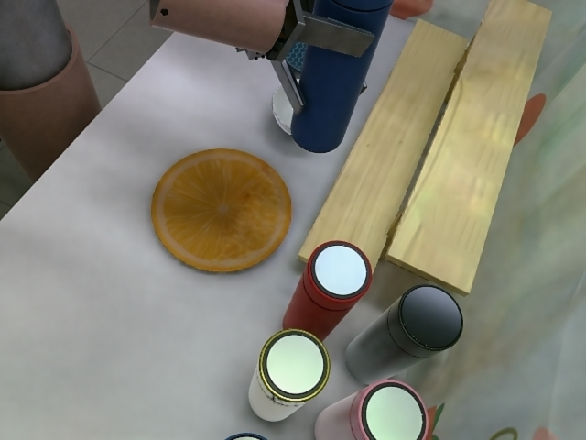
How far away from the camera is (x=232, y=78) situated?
841 millimetres

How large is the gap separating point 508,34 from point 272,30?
552 millimetres

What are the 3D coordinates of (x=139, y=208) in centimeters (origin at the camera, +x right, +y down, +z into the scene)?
(-22.8, -1.7, 70.5)

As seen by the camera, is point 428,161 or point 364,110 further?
point 364,110

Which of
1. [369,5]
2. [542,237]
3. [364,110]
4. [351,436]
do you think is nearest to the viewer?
[369,5]

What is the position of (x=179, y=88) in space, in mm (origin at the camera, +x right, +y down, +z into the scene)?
(-195, -226, 816)

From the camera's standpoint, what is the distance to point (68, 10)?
185.3 centimetres

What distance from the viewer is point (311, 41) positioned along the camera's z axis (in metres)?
0.369

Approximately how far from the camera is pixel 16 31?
0.607 m

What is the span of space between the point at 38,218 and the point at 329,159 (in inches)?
17.65

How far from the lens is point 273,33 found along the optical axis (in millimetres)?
327

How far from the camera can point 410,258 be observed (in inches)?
20.81

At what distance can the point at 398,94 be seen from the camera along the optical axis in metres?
0.782

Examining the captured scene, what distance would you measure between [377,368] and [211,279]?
26.2 centimetres

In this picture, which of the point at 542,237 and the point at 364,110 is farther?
the point at 364,110

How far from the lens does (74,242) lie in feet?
2.193

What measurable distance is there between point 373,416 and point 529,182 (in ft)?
1.311
